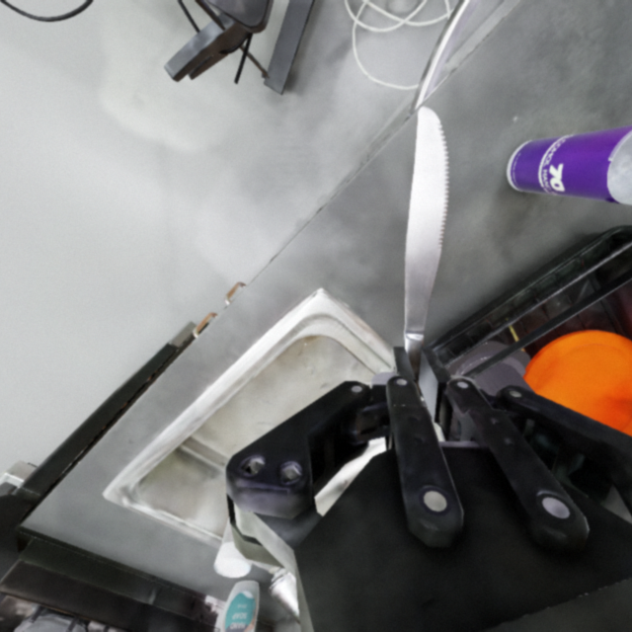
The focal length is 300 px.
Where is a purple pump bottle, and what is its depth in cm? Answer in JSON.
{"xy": [607, 172], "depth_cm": 18.8}
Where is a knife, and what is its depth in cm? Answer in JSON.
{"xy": [427, 209], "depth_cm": 14.0}
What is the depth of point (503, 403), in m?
0.111
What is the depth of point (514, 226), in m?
0.332
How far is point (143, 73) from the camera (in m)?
0.938
